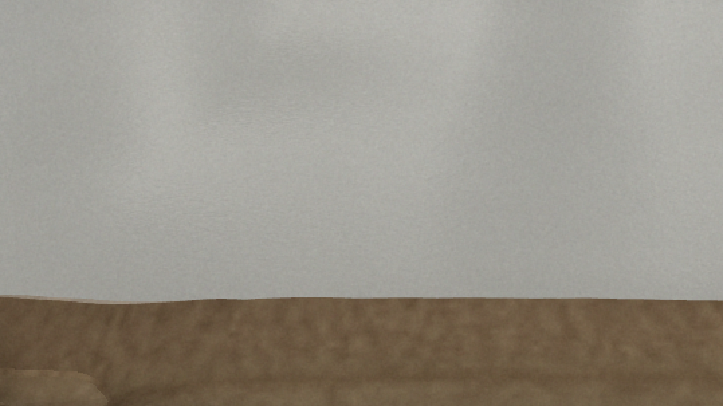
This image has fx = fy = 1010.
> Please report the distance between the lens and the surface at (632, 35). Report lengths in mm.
527 millimetres.
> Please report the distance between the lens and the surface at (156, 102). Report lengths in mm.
457 millimetres.
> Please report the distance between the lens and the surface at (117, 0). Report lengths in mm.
610 millimetres.
